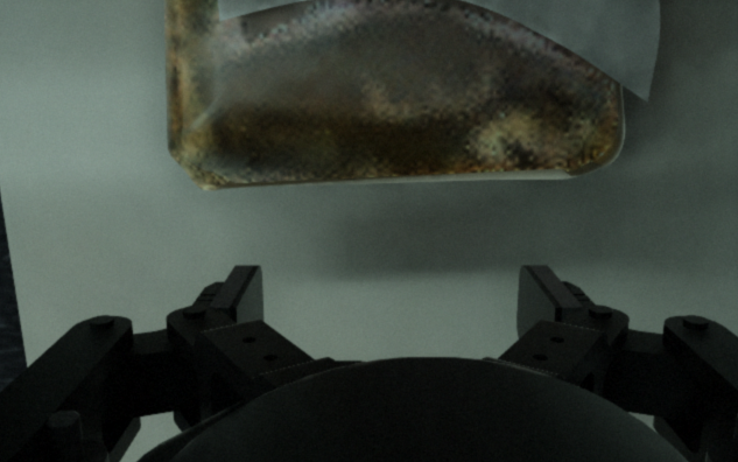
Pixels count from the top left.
pixel [437, 359] camera depth:
7 cm
pixel [515, 82] camera depth:
18 cm
pixel [220, 450] camera depth:
6 cm
pixel [681, 69] camera depth:
22 cm
pixel [493, 415] camera depth:
6 cm
pixel [500, 83] camera depth:
18 cm
estimated depth of pixel [532, 62]:
18 cm
